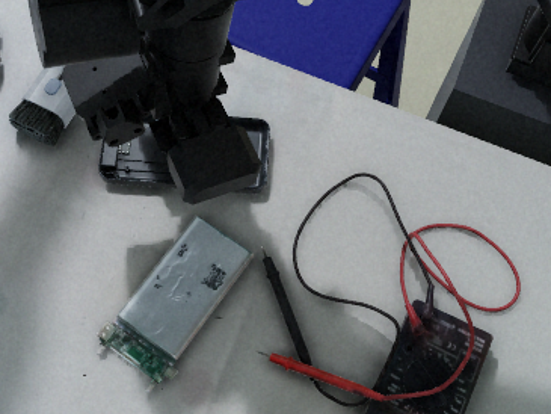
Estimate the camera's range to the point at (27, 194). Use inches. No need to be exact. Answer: 28
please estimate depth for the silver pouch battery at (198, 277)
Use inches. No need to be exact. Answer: 27
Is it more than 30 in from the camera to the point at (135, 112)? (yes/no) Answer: no
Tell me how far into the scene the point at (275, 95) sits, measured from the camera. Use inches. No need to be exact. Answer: 30
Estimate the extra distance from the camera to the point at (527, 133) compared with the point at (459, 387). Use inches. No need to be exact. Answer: 6
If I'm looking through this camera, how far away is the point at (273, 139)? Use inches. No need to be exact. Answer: 30
